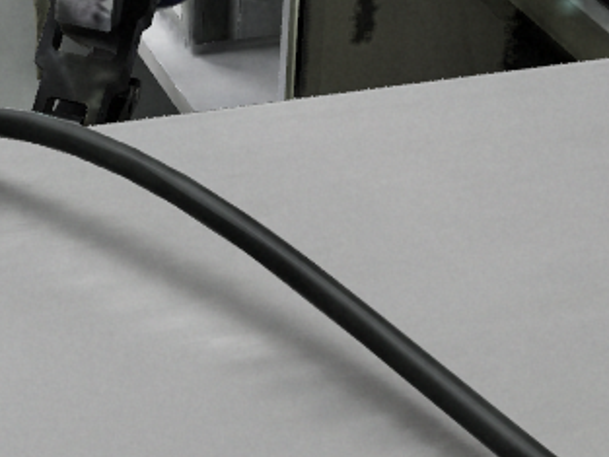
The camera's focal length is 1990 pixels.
How far back from the lens is the spot at <117, 401>? No need to be exact.
Answer:
0.46 m
So how far away from us is the spot at <608, 98> in this picture? No need to be exact.
Answer:
0.61 m
Camera-to-spot at <20, 456> range? No need to be exact.
Answer:
0.44 m
how far away is the spot at <573, 222> from the camera in this shot
No need to be exact.
Answer:
0.55 m
Tell me the distance from the viewpoint to the spot at <462, 90>. No need to be exact.
Answer:
0.61 m
Estimate the camera's range to the spot at <314, 69>. No need to be exact.
Answer:
1.32 m
